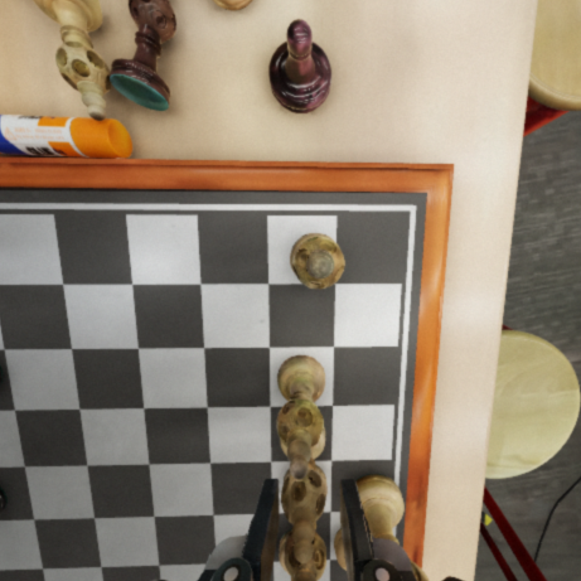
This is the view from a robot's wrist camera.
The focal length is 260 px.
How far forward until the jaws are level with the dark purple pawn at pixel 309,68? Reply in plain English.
0.012 m forward.

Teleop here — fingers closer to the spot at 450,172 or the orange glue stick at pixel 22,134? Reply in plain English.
The spot at 450,172, it's closer.

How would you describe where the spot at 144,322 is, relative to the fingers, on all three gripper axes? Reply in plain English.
To get to the spot at 144,322: 0.099 m left, 0.078 m up and 0.032 m forward.

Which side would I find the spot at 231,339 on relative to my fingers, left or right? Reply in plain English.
My answer: left.

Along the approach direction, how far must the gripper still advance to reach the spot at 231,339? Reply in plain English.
0.036 m.

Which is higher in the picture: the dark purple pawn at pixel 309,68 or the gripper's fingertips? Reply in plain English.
In the picture, the dark purple pawn at pixel 309,68 appears higher than the gripper's fingertips.

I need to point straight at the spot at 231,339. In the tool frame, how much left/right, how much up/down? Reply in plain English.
To center the spot at 231,339 on the tool axis, the gripper moves 0.048 m left and 0.067 m up.

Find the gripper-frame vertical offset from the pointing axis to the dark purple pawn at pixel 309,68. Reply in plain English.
The TCP, moving up or down in the gripper's frame to center on the dark purple pawn at pixel 309,68, needs to go 0.216 m up.

